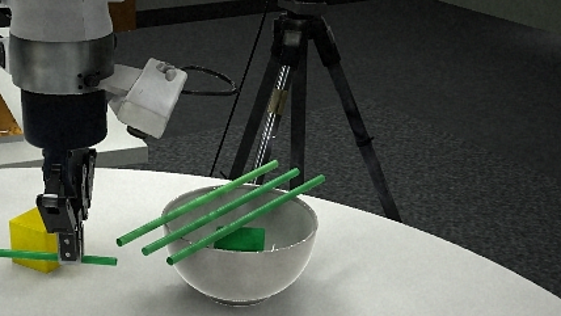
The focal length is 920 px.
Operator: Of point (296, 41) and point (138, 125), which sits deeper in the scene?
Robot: point (296, 41)
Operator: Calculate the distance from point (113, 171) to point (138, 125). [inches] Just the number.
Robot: 17.8
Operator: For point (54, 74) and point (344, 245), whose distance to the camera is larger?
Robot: point (344, 245)
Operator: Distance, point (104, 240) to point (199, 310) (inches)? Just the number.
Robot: 7.1
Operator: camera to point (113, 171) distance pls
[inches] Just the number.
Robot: 47.2
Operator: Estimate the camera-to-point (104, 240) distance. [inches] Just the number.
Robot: 40.0
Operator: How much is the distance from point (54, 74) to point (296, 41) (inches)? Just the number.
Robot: 27.6
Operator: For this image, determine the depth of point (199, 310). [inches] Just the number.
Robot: 35.1
